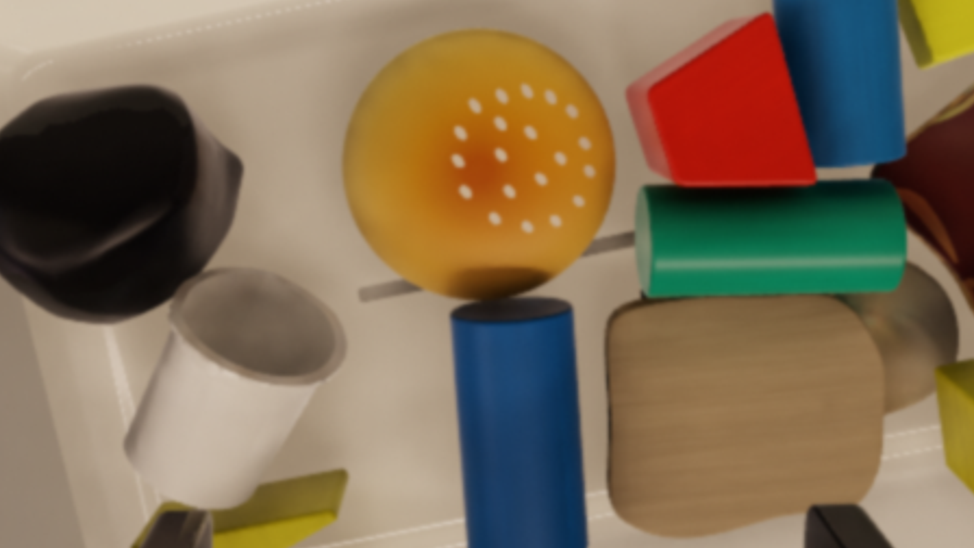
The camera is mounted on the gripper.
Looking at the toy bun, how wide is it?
around 7 centimetres

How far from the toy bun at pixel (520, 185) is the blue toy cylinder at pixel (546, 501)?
around 8 centimetres

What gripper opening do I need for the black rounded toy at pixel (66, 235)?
around 6 centimetres

